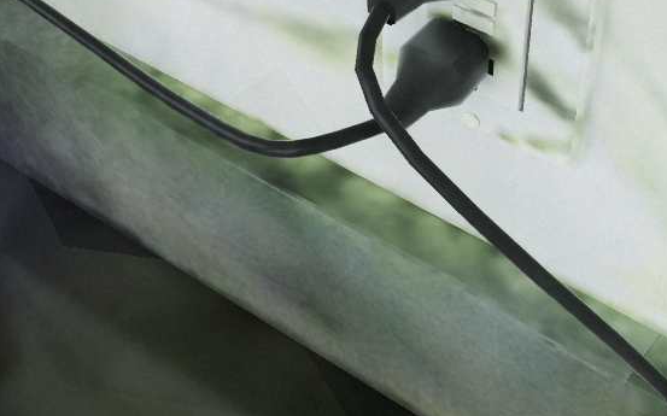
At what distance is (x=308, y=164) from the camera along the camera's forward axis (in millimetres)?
487

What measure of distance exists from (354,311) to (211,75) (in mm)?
107

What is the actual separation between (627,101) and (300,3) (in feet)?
0.392

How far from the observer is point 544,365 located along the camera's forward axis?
44.6 cm

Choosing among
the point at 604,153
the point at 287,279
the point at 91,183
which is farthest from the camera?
the point at 91,183

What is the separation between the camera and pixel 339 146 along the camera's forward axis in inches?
14.09

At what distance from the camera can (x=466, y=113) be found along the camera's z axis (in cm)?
40.9

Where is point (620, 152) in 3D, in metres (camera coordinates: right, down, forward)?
(0.084, -0.016, 0.388)

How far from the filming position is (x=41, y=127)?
0.575 m

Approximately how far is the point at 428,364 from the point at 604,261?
0.315ft

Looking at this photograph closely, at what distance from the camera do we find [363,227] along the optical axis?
46.6 centimetres

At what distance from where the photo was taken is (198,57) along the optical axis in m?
0.499

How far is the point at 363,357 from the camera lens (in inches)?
20.71

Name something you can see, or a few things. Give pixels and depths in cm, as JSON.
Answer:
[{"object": "black plug", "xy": [431, 64], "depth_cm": 37.1}]

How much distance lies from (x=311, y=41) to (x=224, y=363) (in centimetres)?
16.7

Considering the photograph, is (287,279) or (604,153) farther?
(287,279)

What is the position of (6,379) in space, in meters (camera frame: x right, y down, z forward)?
(-0.140, 0.073, 0.551)

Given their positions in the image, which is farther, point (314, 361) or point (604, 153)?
point (314, 361)
